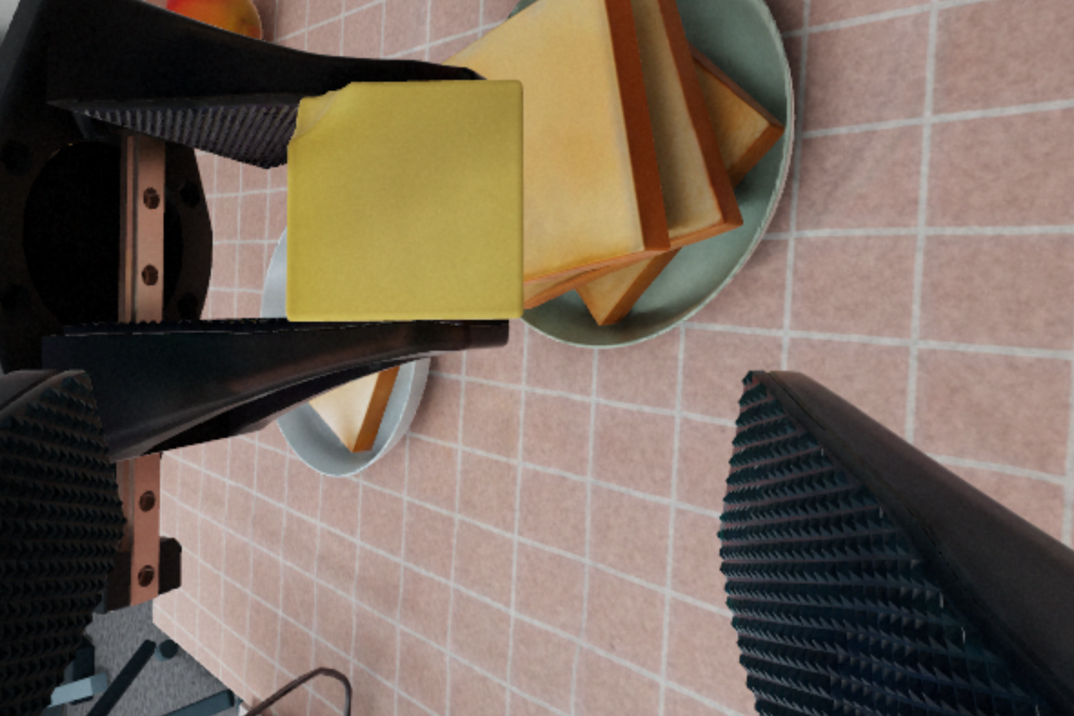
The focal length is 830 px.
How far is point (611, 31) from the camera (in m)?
0.306
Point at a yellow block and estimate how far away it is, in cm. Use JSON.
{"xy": [420, 184], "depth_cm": 11.9}
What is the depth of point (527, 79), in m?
0.343
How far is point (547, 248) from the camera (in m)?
0.338
